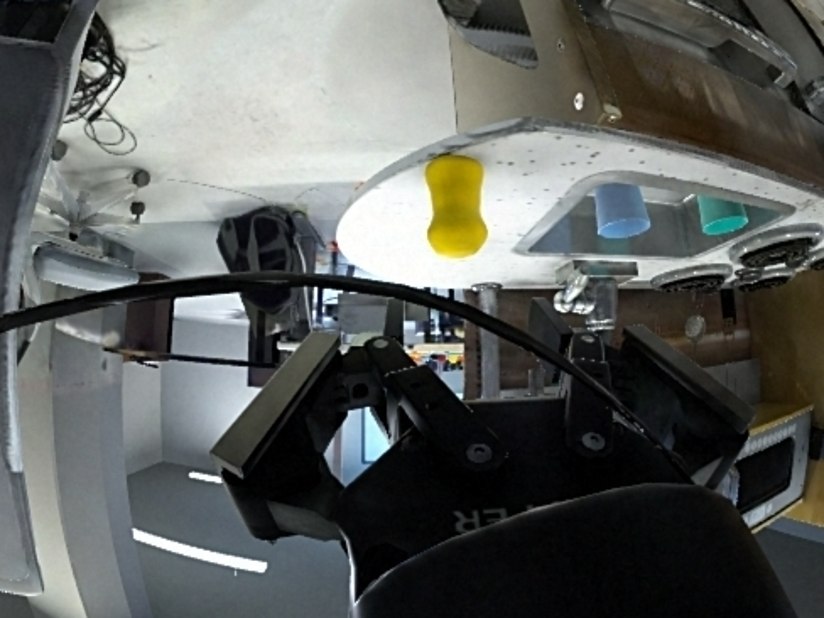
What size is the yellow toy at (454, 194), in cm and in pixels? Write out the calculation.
Real span ≈ 5.3 cm
Opposite edges: (453, 155), (458, 258)
Span in pixels = √((458 − 453)² + (258 − 155)²) = 103 px
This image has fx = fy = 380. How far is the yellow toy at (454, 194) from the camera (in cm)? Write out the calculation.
Depth = focal length × real span ÷ span in pixels = 380 × 5.3 ÷ 103 = 19.6 cm
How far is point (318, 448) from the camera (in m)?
0.098
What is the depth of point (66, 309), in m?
0.045
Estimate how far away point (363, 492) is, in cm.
6.7
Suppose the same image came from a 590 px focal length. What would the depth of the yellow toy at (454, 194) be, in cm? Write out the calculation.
Depth = focal length × real span ÷ span in pixels = 590 × 5.3 ÷ 103 = 30.4 cm
